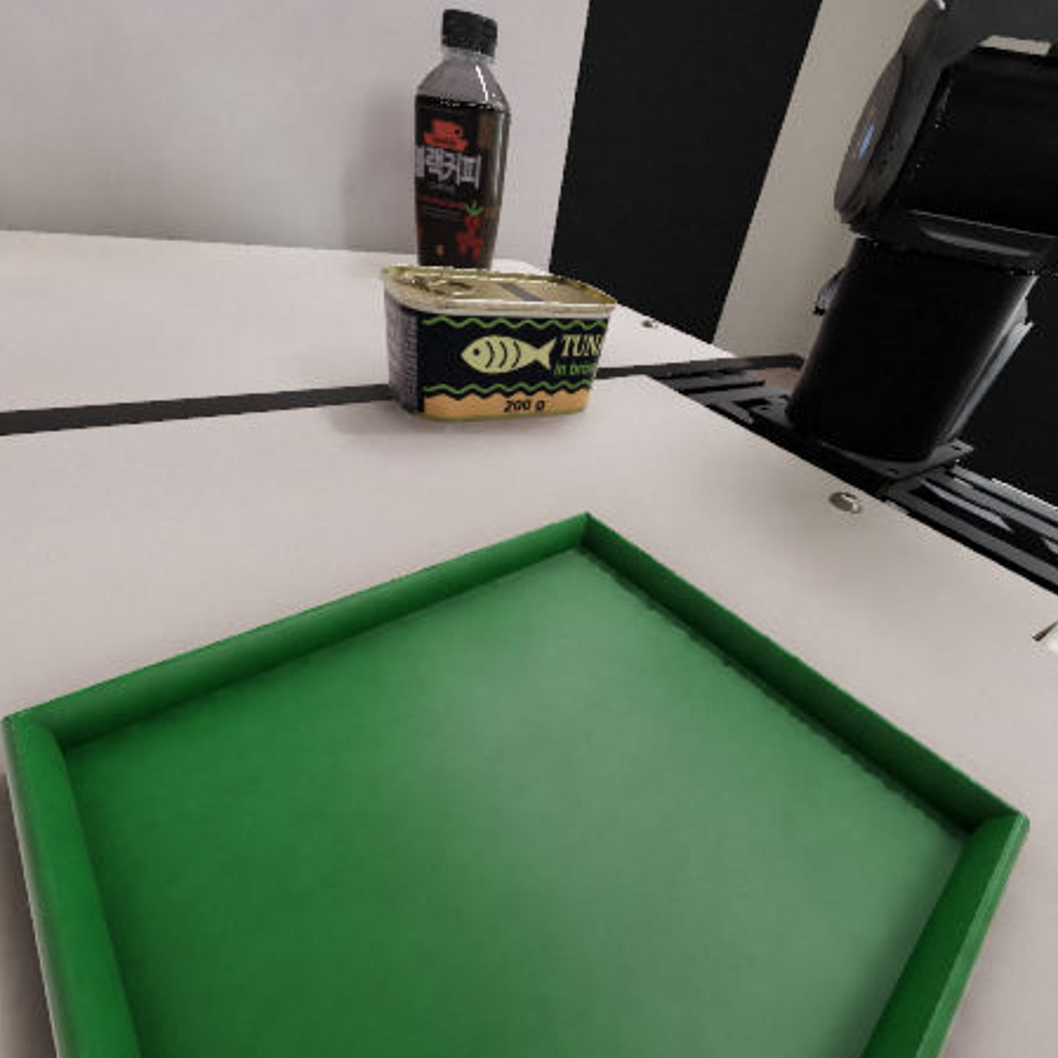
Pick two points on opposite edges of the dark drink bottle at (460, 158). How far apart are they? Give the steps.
Physical size ≈ 6.8 cm
Opposite edges: (414, 157), (506, 160)
Size in pixels = √((506 − 414)² + (160 − 157)²) = 92 px
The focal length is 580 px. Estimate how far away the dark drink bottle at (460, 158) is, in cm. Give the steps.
Depth = focal length × physical size ÷ size in pixels = 580 × 6.8 ÷ 92 = 42.9 cm
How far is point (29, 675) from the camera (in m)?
0.12
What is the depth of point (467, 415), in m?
0.24
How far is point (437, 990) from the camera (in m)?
0.08
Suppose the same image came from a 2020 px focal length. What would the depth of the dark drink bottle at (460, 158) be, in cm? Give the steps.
Depth = focal length × physical size ÷ size in pixels = 2020 × 6.8 ÷ 92 = 149.3 cm
